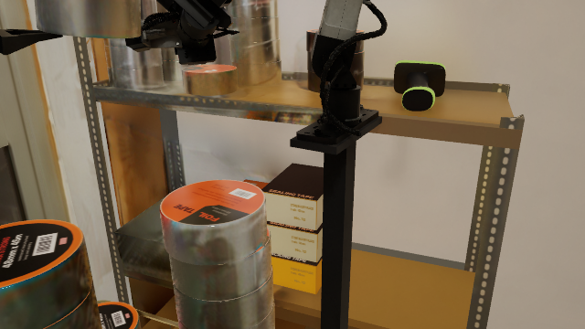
[INFO] depth margin the surface at x=2, y=58 over the surface at x=69, y=224: 0.76 m
[INFO] depth margin the surface at x=224, y=69 over the surface at x=314, y=49: 0.34 m
[INFO] lens-to-surface at x=11, y=137 distance: 1.27 m
[INFO] camera range to the surface at x=247, y=179: 1.38 m
[INFO] the surface at x=137, y=235 depth (from camera): 1.27 m
[INFO] measured distance the surface at x=314, y=49 to the surface at x=224, y=69: 0.39 m
[INFO] dist the surface at x=69, y=224 to the surface at x=2, y=58: 1.00 m
